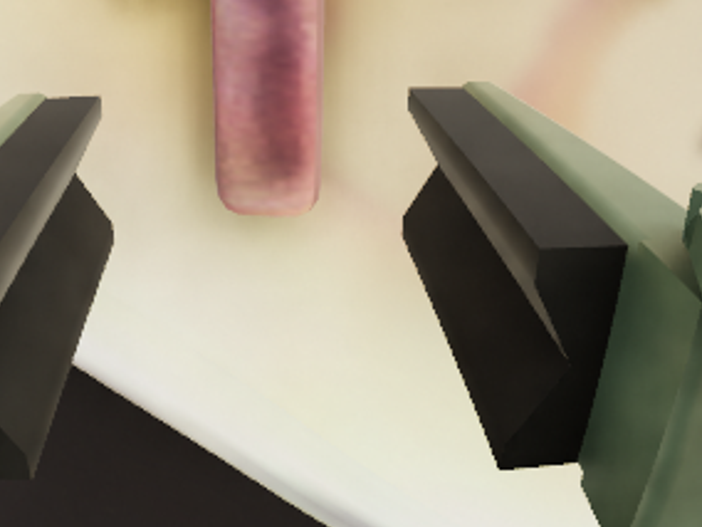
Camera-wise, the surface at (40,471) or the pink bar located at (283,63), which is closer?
The pink bar located at (283,63)

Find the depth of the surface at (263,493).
1238 mm

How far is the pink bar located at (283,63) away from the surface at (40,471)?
1222 mm

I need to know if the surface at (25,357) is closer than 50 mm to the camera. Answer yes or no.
No

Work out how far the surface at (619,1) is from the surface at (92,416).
1133 mm

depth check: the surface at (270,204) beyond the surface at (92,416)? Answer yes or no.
No

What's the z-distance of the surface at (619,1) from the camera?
132 mm

